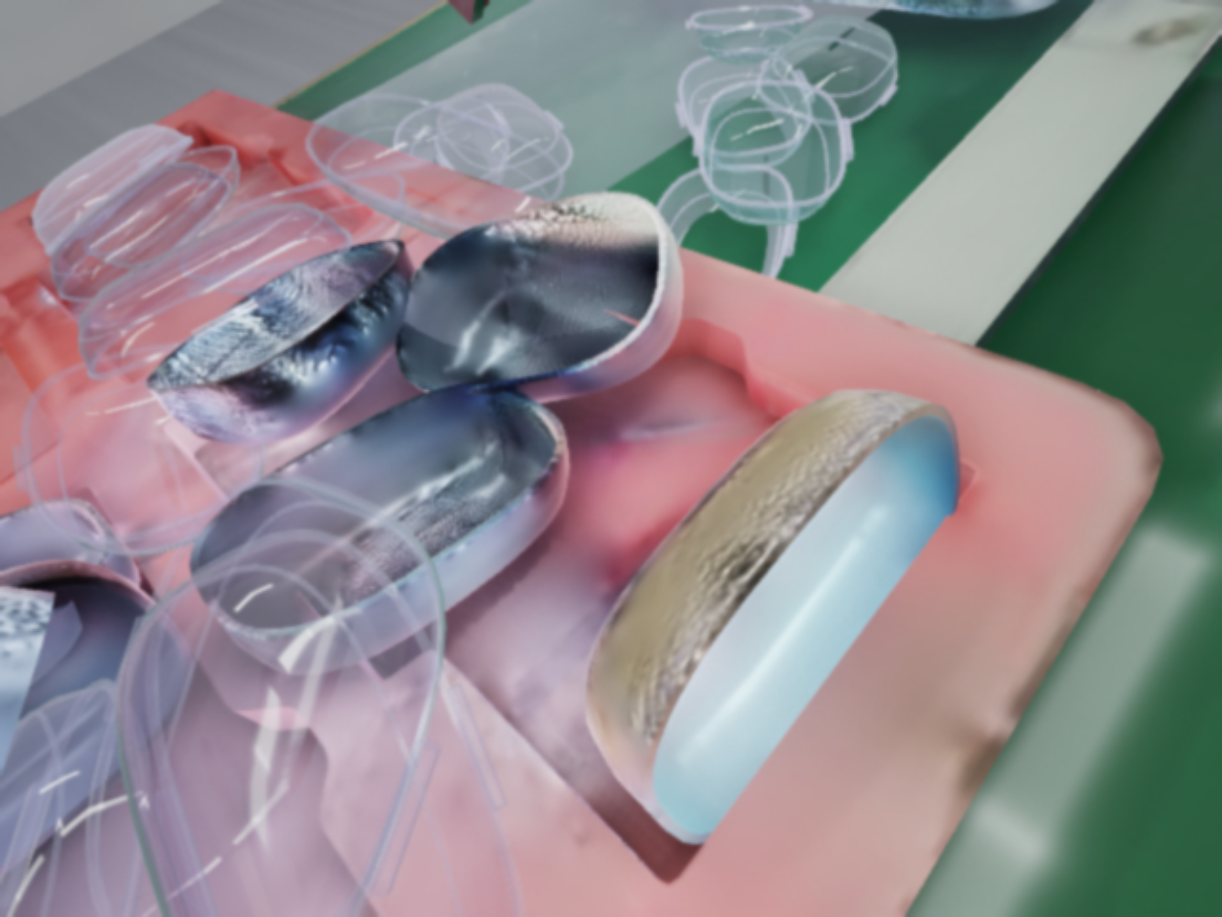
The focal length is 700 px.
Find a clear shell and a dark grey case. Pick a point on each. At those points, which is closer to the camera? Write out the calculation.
Clear shell: at (388, 788), depth ≈ 7.1 cm
Dark grey case: at (524, 308), depth ≈ 16.4 cm
Depths: 7.1 < 16.4
Answer: clear shell
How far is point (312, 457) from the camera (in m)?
0.127
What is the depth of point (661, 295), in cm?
12.5
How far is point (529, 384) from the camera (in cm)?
13.4
